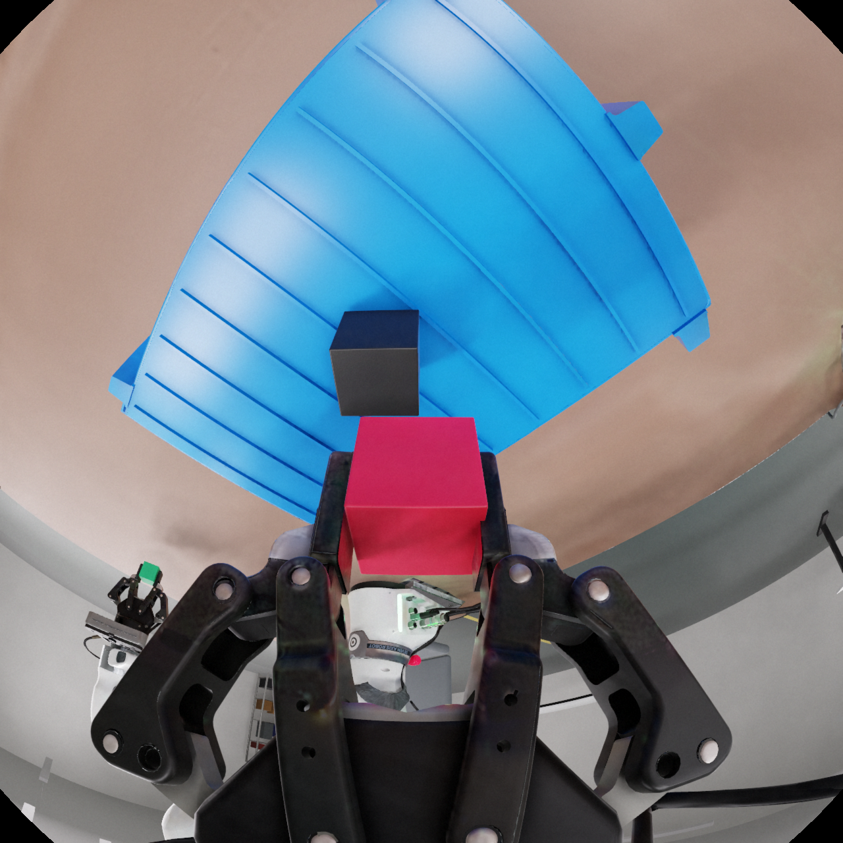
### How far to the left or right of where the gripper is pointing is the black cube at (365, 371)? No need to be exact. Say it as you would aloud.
left two centimetres

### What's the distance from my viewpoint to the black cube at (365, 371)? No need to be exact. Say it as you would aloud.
fifteen centimetres

